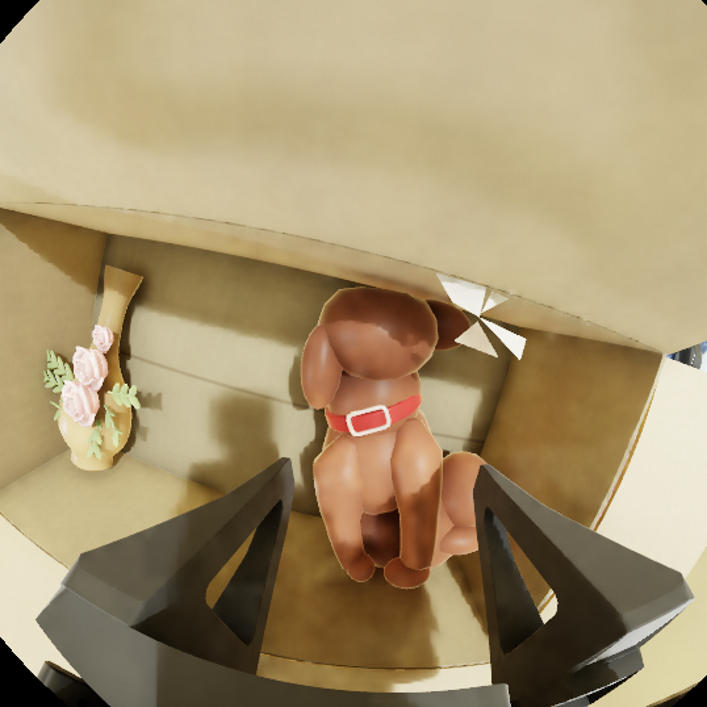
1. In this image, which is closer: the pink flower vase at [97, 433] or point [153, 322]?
the pink flower vase at [97, 433]
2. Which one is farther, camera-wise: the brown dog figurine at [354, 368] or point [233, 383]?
point [233, 383]
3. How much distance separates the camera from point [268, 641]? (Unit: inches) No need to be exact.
4 inches
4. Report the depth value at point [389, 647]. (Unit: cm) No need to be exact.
10 centimeters
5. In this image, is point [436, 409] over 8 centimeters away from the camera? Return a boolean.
true
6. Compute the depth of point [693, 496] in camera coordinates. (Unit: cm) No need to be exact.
6 centimeters
